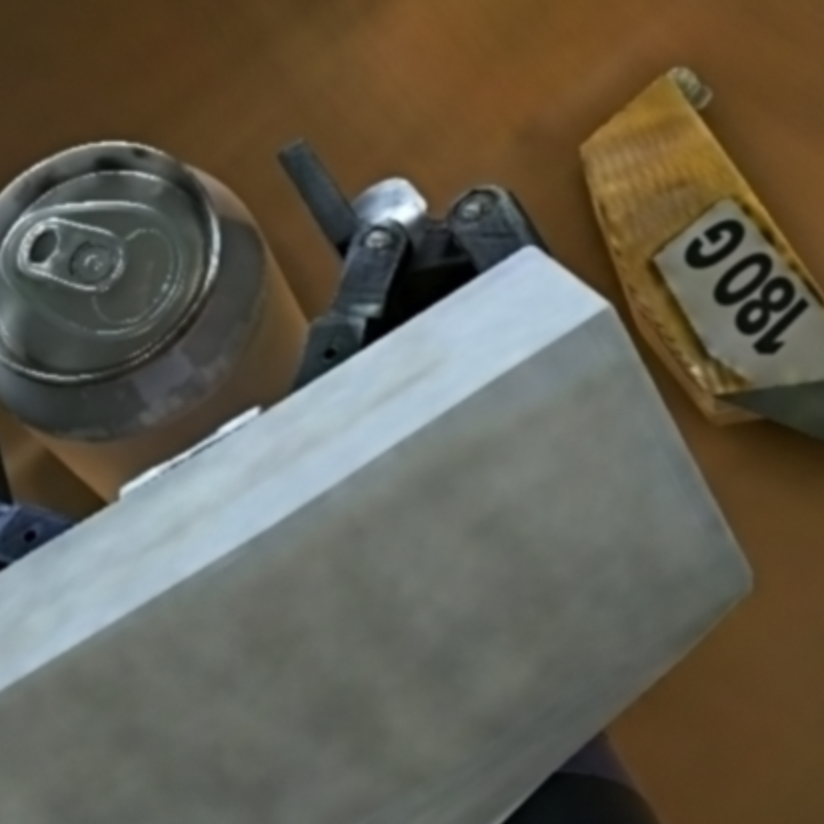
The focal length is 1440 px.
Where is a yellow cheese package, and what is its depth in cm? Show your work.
Pixel: (697, 228)
Edges: (617, 114), (808, 434)
Apparent size = sqrt((808 - 617)^2 + (434 - 114)^2) = 373 px
True size: about 9.3 cm
Depth = focal length * true size / apparent size = 1440 * 9.3 / 373 = 35.9 cm
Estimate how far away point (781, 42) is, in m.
0.413
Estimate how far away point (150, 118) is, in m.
0.399
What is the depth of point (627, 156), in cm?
37.0
